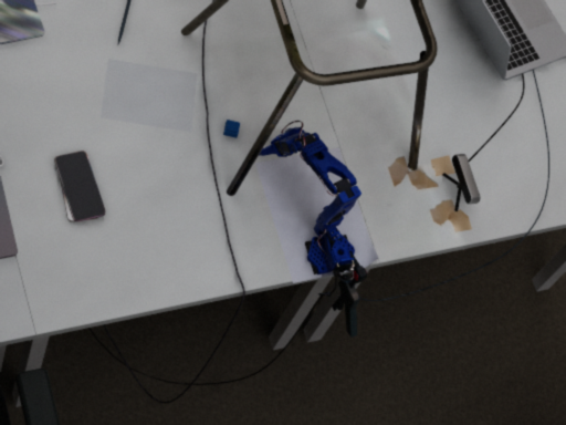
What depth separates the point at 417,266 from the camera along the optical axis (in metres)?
4.614

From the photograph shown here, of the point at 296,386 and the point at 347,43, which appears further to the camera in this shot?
the point at 296,386

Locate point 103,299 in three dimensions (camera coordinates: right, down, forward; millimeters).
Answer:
(-389, 188, 3570)

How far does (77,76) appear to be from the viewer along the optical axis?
12.404 ft

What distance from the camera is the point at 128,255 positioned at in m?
3.626

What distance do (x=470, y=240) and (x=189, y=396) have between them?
3.042 ft

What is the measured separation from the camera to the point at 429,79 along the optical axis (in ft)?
13.097

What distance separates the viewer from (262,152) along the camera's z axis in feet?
12.156

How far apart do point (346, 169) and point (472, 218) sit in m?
0.443

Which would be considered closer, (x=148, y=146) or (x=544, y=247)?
(x=148, y=146)

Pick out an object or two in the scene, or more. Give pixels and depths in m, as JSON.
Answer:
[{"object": "phone", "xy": [90, 195], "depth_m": 3.650}]

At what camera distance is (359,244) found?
3.764 metres

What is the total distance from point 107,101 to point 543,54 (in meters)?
1.099

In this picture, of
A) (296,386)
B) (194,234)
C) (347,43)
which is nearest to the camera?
(194,234)

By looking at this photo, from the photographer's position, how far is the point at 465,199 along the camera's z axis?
3.797 m

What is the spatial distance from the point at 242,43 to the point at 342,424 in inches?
43.03

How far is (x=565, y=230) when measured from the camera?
15.647 feet

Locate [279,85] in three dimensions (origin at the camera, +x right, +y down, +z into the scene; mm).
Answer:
(-9, -299, 3890)
